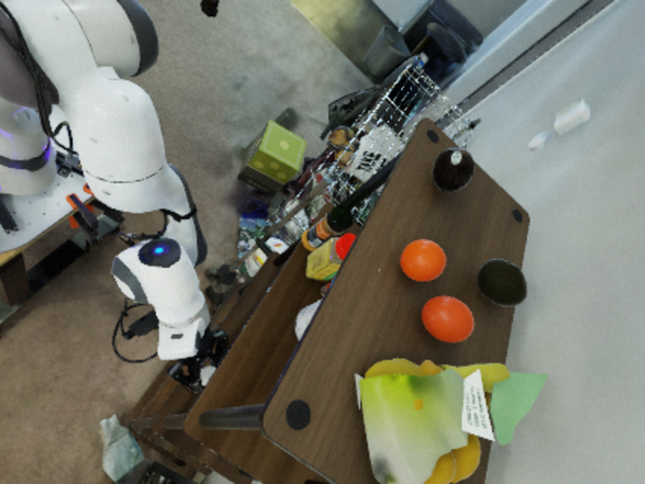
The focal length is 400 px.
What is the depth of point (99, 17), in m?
0.477
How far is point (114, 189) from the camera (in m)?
0.541
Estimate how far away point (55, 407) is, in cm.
142.2
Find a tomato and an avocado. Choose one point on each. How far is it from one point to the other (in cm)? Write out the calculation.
Tomato: at (444, 318), depth ≈ 49.6 cm
Avocado: at (509, 282), depth ≈ 57.1 cm
Gap across the image ≈ 12.3 cm
Depth gap = 57.1 − 49.6 = 7.5 cm
Total distance = √(gap across the image² + depth gap²) = √(12.3² + 7.5²) = 14.4 cm
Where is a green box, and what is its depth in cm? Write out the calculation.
Pixel: (273, 174)
Opposite edges: (256, 188), (289, 131)
Apparent size = √((289 − 256)² + (188 − 131)²) = 66 px
Actual size ≈ 35.7 cm
Distance from the camera = focal length × actual size / apparent size = 400 × 35.7 / 66 = 216.4 cm
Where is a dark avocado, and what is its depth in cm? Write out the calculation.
Pixel: (459, 165)
Opposite edges: (431, 170), (475, 170)
Apparent size = 475 − 431 = 44 px
Actual size ≈ 6.6 cm
Distance from the camera = focal length × actual size / apparent size = 400 × 6.6 / 44 = 60.0 cm
